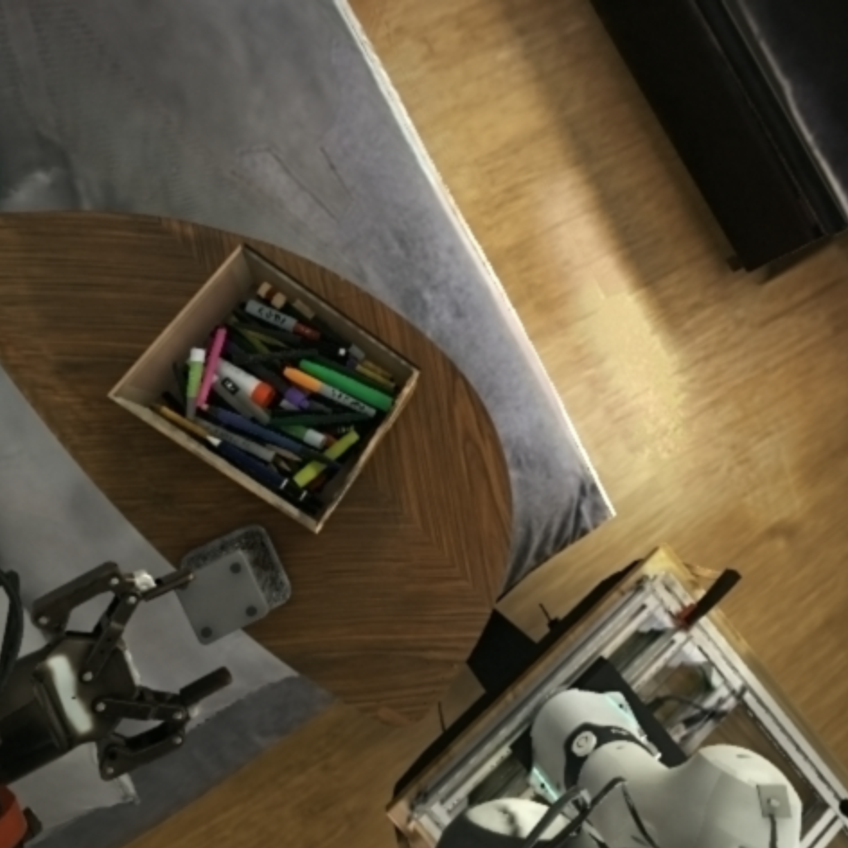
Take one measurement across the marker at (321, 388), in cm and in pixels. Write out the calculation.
Real span ≈ 10.6 cm
Edges: (285, 370), (374, 414)
Span in the image = √((374 - 285)² + (414 - 370)²) = 99 px
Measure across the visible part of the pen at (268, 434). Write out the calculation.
Real span ≈ 15.5 cm
Edges: (202, 406), (341, 466)
Span in the image = √((341 - 202)² + (466 - 406)²) = 151 px
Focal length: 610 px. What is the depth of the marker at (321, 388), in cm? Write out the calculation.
Distance = focal length × real span / span in the image = 610 × 10.6 / 99 = 65.3 cm
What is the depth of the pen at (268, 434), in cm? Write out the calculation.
Distance = focal length × real span / span in the image = 610 × 15.5 / 151 = 62.6 cm
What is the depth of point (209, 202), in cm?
119.7
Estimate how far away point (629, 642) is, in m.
0.947
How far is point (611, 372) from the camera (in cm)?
191.1
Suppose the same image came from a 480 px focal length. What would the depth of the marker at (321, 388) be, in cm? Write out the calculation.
Distance = focal length × real span / span in the image = 480 × 10.6 / 99 = 51.4 cm
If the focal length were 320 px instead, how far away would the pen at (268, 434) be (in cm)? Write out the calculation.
Distance = focal length × real span / span in the image = 320 × 15.5 / 151 = 32.8 cm
